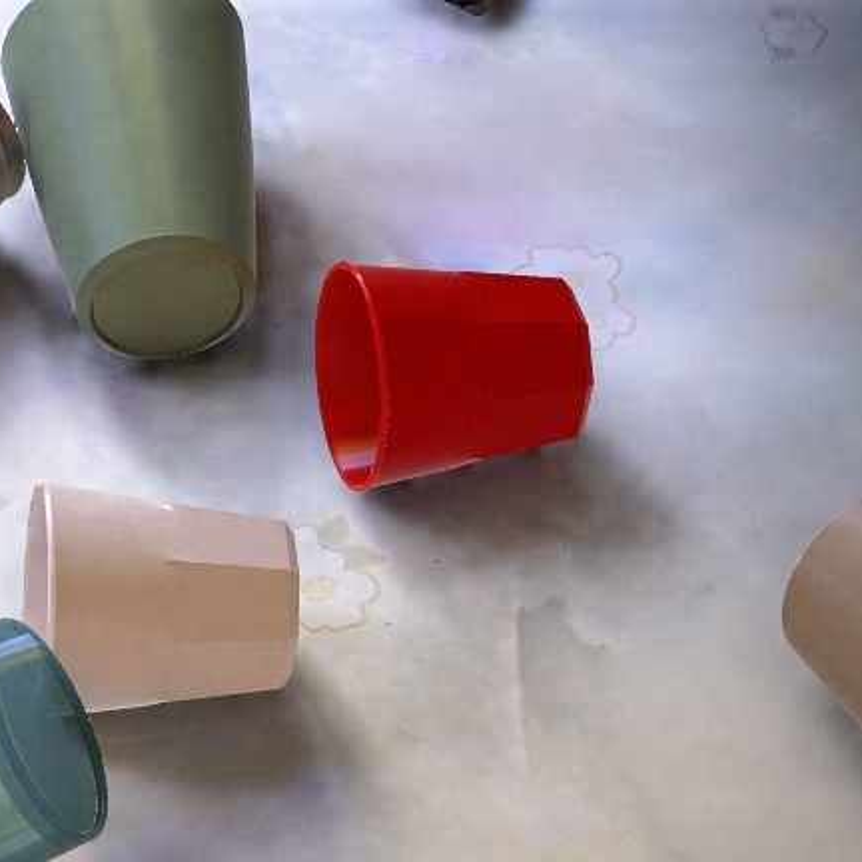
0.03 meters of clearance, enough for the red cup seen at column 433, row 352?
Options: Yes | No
No
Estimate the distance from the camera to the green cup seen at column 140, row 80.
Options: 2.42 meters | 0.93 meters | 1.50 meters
1.50 meters
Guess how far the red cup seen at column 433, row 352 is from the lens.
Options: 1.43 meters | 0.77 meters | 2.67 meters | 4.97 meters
1.43 meters
